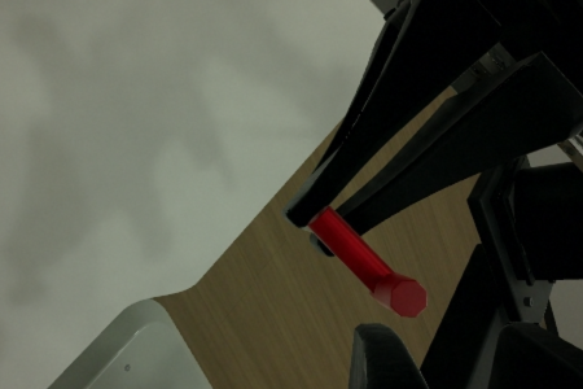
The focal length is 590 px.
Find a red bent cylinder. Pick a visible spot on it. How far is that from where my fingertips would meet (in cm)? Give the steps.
Where the fingertips would meet: at (438, 361), depth: about 11.9 cm
Red bent cylinder: at (388, 282), depth: about 15.0 cm
Forward = object depth - fingertip depth = 15.0 - 11.9 = 3.1 cm
Right of the fingertips: about -0.2 cm
Down from the fingertips: about -1.4 cm
Total distance = sqrt(forward^2 + right^2 + down^2) = sqrt(3.1^2 + (-0.2)^2 + (-1.4)^2) = 3.4 cm
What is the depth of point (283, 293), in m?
1.650
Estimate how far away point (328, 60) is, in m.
0.511
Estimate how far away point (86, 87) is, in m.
0.323
